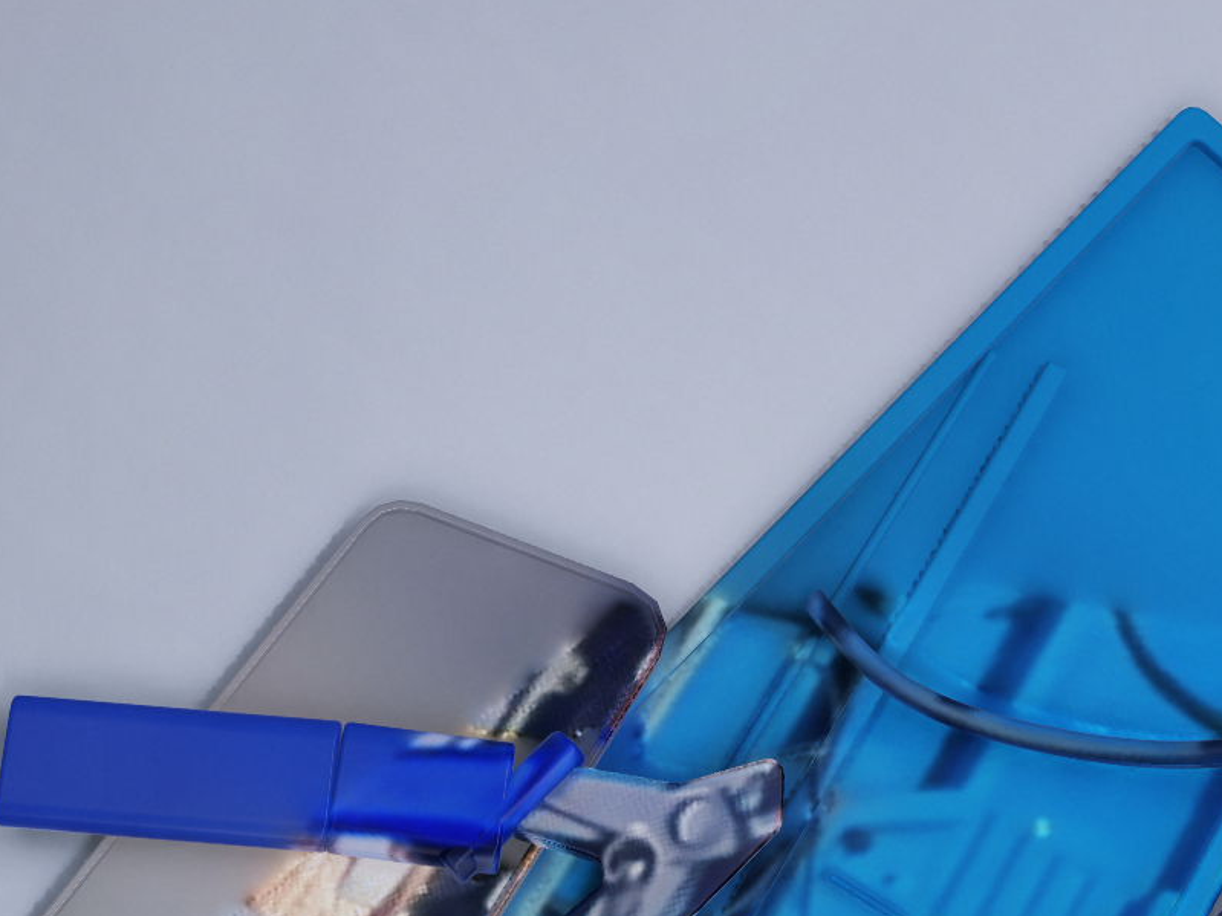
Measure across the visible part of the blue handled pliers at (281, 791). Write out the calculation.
Actual span: about 13.7 cm
Endpoints: (3, 755), (756, 853)
Span in the image = sqrt((756 - 3)^2 + (853 - 755)^2) = 759 px
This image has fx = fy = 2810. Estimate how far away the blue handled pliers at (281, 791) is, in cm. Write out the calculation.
Depth = focal length * actual span / span in the image = 2810 * 13.7 / 759 = 50.7 cm
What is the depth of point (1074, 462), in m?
0.554
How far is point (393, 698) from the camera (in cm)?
52.4
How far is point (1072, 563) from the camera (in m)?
0.546
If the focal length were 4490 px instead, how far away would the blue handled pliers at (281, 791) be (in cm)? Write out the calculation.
Depth = focal length * actual span / span in the image = 4490 * 13.7 / 759 = 81.0 cm
